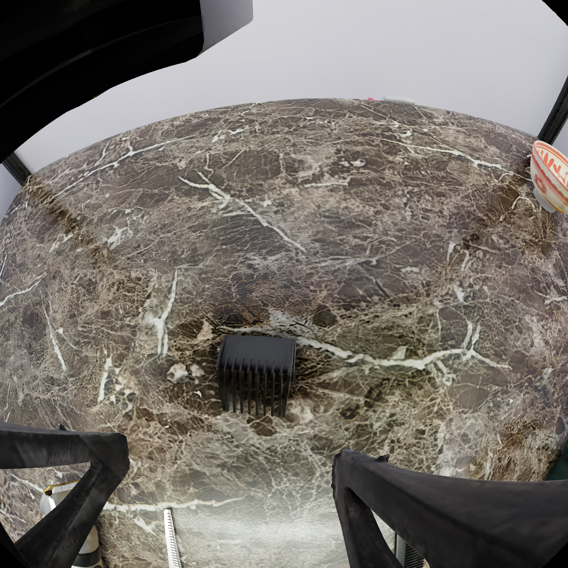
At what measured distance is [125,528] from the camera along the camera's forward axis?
0.114 m

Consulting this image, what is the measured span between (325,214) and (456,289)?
12.8 cm

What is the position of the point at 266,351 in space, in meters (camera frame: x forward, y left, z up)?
(0.164, 0.011, -0.043)

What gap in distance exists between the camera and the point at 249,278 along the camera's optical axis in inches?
7.85

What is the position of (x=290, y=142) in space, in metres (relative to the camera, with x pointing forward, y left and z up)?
(0.274, -0.008, 0.163)

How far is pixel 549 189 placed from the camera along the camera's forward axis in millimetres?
181

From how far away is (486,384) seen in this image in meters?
0.147

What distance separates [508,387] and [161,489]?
27.0 centimetres

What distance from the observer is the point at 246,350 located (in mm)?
165

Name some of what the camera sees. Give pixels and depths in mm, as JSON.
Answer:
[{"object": "black clipper guard comb", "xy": [260, 352], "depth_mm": 164}]

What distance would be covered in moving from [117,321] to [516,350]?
0.336 metres

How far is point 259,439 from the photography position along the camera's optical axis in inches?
5.84

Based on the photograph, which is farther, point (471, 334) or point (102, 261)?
point (102, 261)

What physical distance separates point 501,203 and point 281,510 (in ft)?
1.168

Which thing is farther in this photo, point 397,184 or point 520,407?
point 397,184

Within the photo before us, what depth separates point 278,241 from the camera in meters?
0.213

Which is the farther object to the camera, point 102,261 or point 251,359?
point 102,261

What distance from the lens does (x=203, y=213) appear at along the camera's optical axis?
0.766 feet
